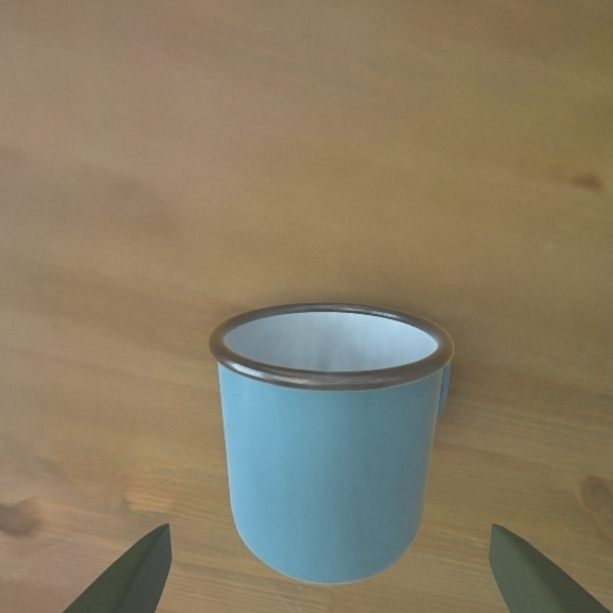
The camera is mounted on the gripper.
(1) Please check if the blue mug located at (360,466)'s width goes beyond 4.9 in.
Solution: no
(2) Okay, and how long is the blue mug located at (360,466) in inches?
Solution: close to 4.3 in
(3) Please tell me the depth of the blue mug located at (360,466) as seen from the camera. (in inches)
Solution: Roughly 4.1 in.
